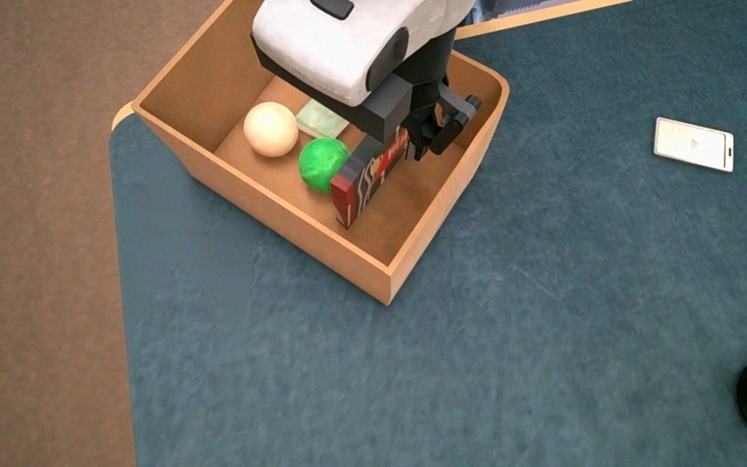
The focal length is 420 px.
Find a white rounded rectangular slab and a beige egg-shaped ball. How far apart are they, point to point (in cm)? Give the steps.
White rounded rectangular slab: at (712, 144), depth ≈ 52.7 cm
Beige egg-shaped ball: at (265, 130), depth ≈ 47.0 cm
Gap across the image ≈ 54.4 cm
Depth gap = 52.7 - 47.0 = 5.7 cm
Straight-line distance = √(gap across the image² + depth gap²) = √(54.4² + 5.7²) = 54.7 cm
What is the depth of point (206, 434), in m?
0.425
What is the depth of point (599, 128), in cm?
53.9
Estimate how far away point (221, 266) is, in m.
0.482
